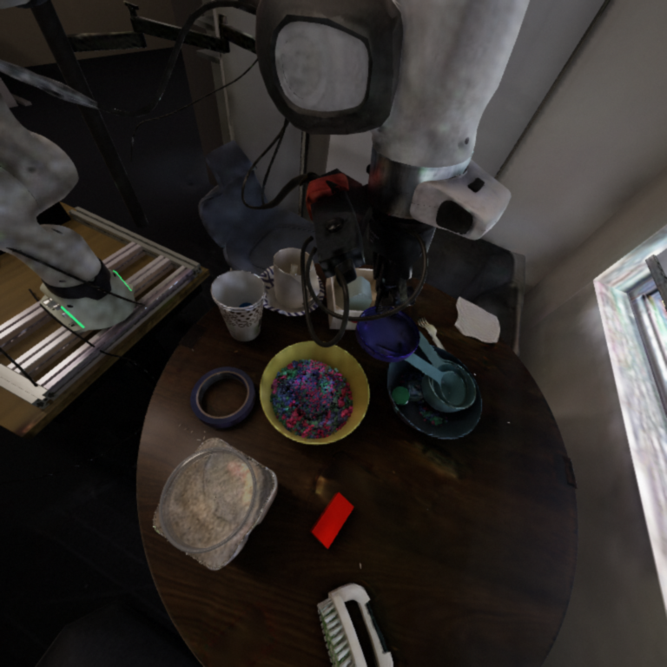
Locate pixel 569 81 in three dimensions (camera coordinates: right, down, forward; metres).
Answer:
(0.938, -1.004, 1.065)

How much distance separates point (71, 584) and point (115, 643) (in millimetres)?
450

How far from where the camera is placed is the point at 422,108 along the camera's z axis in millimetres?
186

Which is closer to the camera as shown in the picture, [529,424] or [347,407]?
[347,407]

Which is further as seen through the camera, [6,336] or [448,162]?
[6,336]

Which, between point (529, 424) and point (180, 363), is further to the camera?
point (529, 424)

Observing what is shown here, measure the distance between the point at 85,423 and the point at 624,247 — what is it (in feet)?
8.571

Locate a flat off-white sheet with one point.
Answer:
[475,320]

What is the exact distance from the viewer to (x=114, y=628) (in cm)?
83.5

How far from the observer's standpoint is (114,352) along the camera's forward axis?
0.716 m

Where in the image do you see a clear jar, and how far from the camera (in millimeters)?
(219, 525), 270 millimeters

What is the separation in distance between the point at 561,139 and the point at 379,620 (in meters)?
1.770

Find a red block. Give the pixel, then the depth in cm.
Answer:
[324,527], 35.9 cm

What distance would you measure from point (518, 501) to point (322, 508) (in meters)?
0.329

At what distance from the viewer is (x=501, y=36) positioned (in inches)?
6.23

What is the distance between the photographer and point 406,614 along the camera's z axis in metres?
0.346

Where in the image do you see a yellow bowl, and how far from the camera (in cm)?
[297, 351], 47.7 cm

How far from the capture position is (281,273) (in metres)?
0.513

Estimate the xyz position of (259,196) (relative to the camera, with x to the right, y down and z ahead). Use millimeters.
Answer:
(-471, -868, 1699)

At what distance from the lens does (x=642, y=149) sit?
1.112 meters

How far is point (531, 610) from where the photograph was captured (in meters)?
0.369
